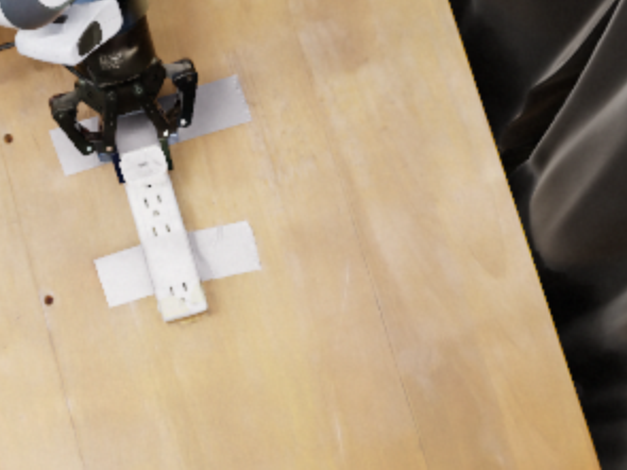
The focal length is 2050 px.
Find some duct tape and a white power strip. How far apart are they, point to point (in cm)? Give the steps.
Duct tape: pixel (213, 247), depth: about 194.0 cm
White power strip: pixel (160, 200), depth: about 193.1 cm
Offset in the image plane: about 6.8 cm
Depth offset = 194.0 - 193.1 = 0.9 cm
Straight-line distance = sqrt(offset in the image plane^2 + depth offset^2) = sqrt(6.8^2 + 0.9^2) = 6.9 cm
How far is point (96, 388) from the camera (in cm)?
191.3
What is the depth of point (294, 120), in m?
1.969
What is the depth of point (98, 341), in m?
1.924
